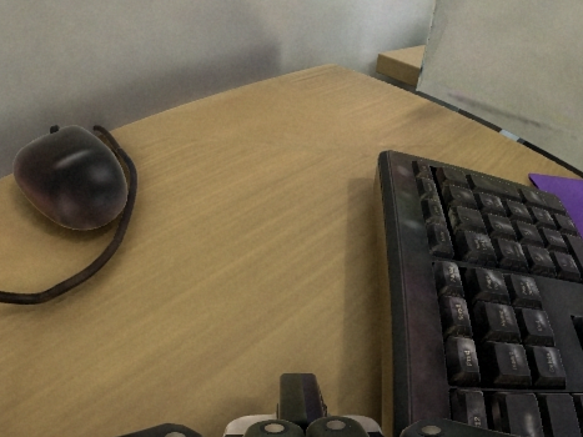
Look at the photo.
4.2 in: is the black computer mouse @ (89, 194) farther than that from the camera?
Yes
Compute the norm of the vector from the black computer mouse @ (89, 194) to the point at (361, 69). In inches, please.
17.1 in
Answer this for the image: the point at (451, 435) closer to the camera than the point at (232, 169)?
Yes
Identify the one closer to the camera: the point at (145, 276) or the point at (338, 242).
The point at (145, 276)
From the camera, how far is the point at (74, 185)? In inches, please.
7.0 in
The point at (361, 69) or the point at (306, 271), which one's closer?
The point at (306, 271)
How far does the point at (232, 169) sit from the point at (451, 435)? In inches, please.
8.3 in
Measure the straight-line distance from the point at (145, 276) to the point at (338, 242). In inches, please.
3.9 in
